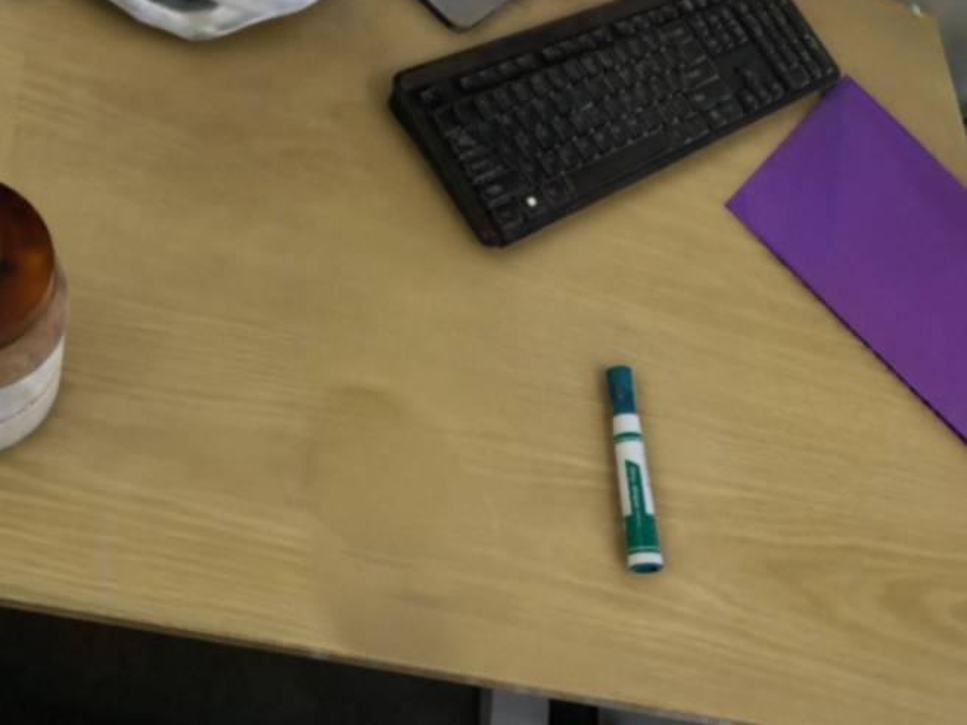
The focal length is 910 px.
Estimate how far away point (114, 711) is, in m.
1.120
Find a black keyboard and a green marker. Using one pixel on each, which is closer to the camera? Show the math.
Black keyboard: pixel (550, 112), depth ≈ 65.3 cm
Green marker: pixel (641, 538), depth ≈ 53.6 cm
Compare the depths: 53.6 < 65.3
Answer: green marker
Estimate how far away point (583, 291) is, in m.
0.625
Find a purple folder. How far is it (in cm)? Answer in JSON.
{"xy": [935, 316], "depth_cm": 72.7}
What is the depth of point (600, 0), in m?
0.768
